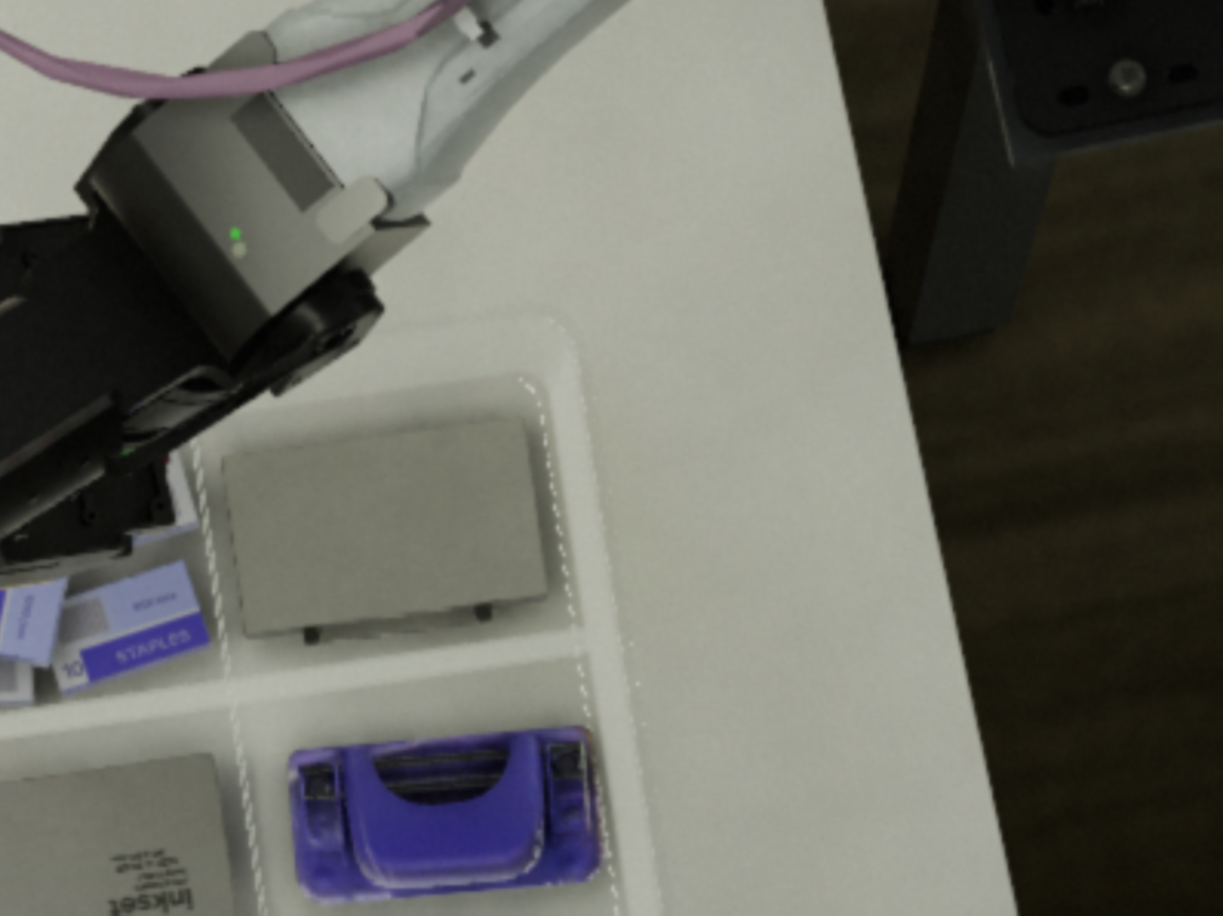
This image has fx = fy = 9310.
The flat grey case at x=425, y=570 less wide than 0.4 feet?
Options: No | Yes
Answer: Yes
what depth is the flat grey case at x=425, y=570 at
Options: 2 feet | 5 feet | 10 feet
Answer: 10 feet
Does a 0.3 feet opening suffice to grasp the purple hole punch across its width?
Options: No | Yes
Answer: Yes
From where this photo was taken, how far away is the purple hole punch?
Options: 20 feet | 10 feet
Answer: 10 feet
